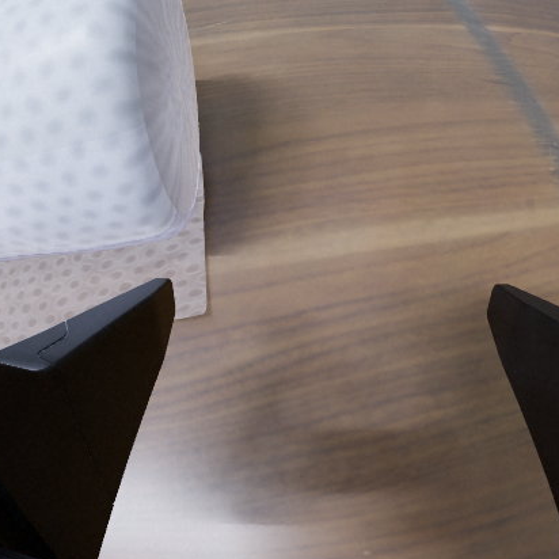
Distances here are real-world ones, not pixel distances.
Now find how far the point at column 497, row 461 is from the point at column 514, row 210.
Approximately 0.127 m.

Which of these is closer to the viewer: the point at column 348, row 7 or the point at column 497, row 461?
The point at column 497, row 461.

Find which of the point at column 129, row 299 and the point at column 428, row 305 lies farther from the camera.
The point at column 428, row 305.

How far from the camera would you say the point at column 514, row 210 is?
Approximately 0.199 m.

